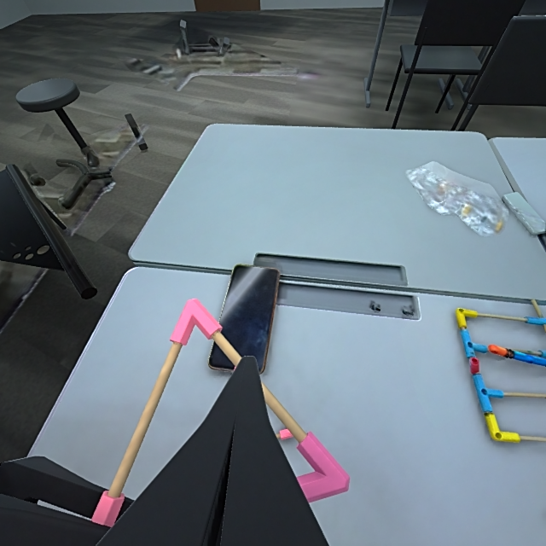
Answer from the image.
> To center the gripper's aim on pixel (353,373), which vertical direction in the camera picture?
Head down to aim at pixel (353,373).
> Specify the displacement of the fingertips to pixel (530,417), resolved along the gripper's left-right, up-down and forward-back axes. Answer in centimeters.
That's 30.6 cm right, 22.0 cm down and 11.4 cm forward.
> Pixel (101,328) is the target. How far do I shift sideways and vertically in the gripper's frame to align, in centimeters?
Aligning the claw with pixel (101,328) in gripper coordinates takes 24.7 cm left and 19.0 cm down.
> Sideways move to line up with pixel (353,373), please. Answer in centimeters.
Best guess: 11.3 cm right.
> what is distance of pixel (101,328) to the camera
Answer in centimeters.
It's roughly 39.3 cm from the lens.
